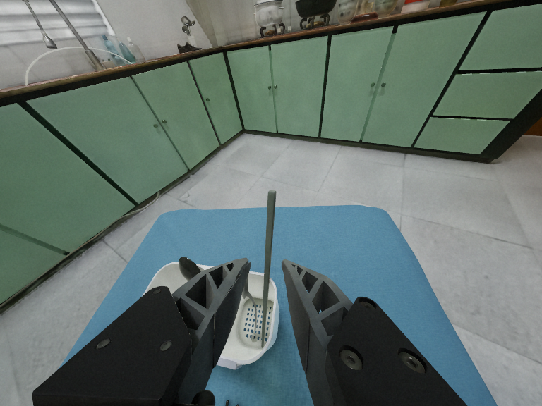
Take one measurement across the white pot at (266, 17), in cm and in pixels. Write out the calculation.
Real size ~ 22.5 cm
Edge pixels: (255, 16), (282, 10)
Size in pixels = sqrt((282 - 255)**2 + (16 - 10)**2) = 28 px
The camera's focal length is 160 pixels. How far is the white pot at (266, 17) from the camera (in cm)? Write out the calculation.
Depth = focal length * real size / size in pixels = 160 * 22.5 / 28 = 128.6 cm
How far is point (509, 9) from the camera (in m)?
0.727
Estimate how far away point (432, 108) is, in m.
1.073
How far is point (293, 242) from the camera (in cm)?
34.5
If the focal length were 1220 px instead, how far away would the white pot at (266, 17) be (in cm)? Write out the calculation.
Depth = focal length * real size / size in pixels = 1220 * 22.5 / 28 = 980.4 cm
